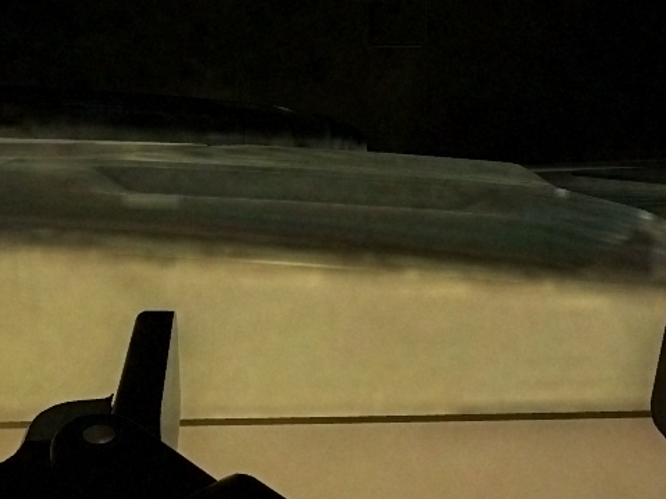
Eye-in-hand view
1. What forward distance along the approach axis separates the fingertips from the spot at (49,295)?
A: 2.0 centimetres
B: 4.3 centimetres
C: 9.4 centimetres
D: 20.5 centimetres
A: 2.0 centimetres
2. How far do I need to slide sideways to line up with the spot at (49,295)?
A: right: 7.3 centimetres
B: left: 7.3 centimetres
B: left: 7.3 centimetres
